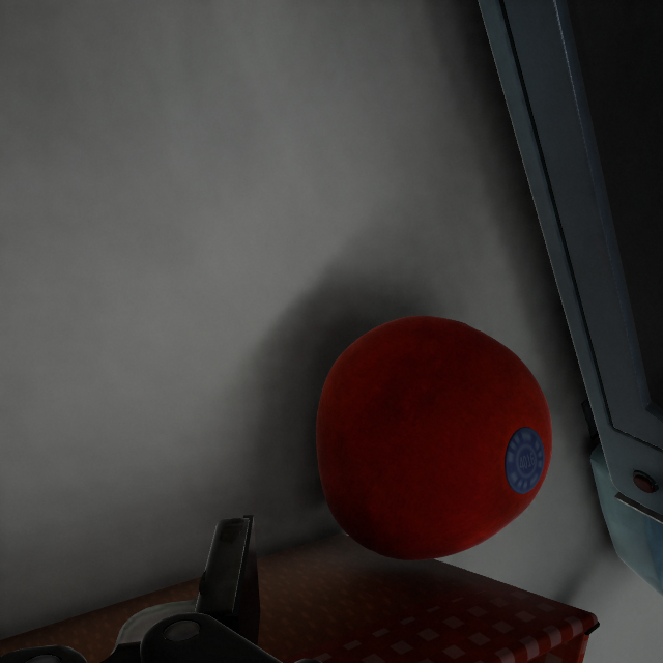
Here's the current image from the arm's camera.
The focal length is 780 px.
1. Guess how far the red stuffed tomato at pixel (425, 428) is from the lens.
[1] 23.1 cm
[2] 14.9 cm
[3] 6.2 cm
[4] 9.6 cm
1
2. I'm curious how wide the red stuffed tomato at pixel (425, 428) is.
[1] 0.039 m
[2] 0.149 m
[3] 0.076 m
3
